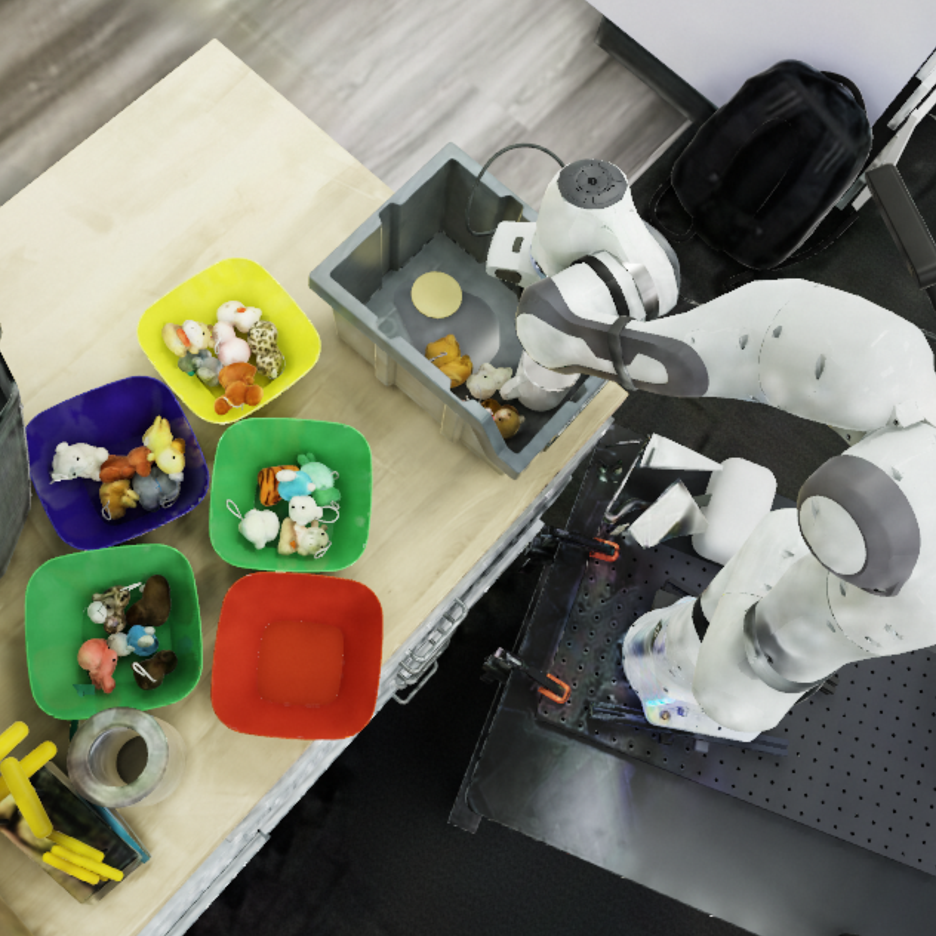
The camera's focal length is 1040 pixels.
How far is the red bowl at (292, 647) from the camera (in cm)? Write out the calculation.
Actual size ≈ 19.9 cm
Edge pixels: (215, 648), (381, 664)
Size in pixels = √((381 - 215)² + (664 - 648)²) = 167 px
Depth = focal length · actual size / size in pixels = 1040 · 19.9 / 167 = 123.9 cm
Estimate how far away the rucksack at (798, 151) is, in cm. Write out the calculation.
Actual size ≈ 48.6 cm
Edge pixels: (708, 245), (858, 90)
Size in pixels = √((858 - 708)² + (245 - 90)²) = 216 px
Depth = focal length · actual size / size in pixels = 1040 · 48.6 / 216 = 234.0 cm
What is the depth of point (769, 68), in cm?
227.4
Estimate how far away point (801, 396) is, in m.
0.85
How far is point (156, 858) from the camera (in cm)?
123.3
